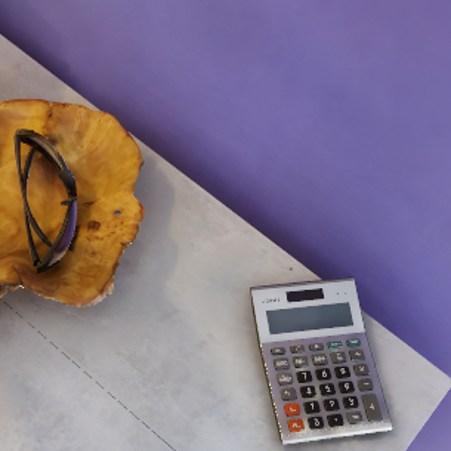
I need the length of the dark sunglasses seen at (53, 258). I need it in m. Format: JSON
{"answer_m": 0.118}
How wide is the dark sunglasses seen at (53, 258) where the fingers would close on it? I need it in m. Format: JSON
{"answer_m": 0.050}
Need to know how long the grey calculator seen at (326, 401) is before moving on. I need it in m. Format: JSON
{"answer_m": 0.141}
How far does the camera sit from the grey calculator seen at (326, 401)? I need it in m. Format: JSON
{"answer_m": 0.871}
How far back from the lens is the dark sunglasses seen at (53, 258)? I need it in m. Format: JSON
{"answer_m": 0.884}
